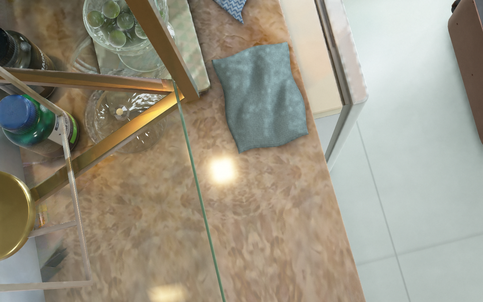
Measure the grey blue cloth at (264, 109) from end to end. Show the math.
Actual size: about 15.2 cm
Edge pixels: (249, 48), (274, 146)
Apparent size = sqrt((274 - 249)^2 + (146 - 48)^2) = 101 px
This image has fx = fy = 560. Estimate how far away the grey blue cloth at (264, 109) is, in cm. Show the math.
Distance from the camera = focal length * actual size / apparent size = 560 * 15.2 / 101 = 84.3 cm
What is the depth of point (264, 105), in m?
0.796
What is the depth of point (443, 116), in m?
1.668
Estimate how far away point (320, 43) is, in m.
0.917
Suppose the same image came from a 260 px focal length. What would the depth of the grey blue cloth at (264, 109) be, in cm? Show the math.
Distance from the camera = focal length * actual size / apparent size = 260 * 15.2 / 101 = 39.1 cm
